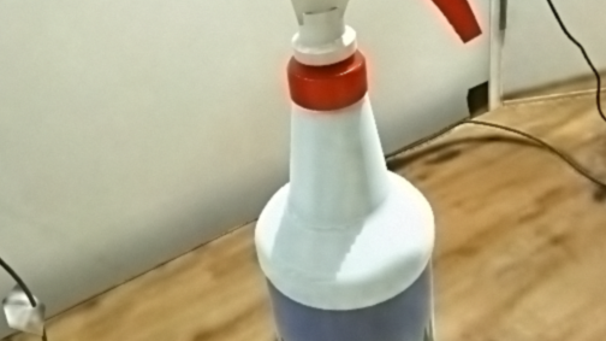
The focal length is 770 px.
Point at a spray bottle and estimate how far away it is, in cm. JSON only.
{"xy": [330, 274], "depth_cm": 32.7}
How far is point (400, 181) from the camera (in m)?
0.37
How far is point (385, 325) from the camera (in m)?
0.34
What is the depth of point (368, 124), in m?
0.32
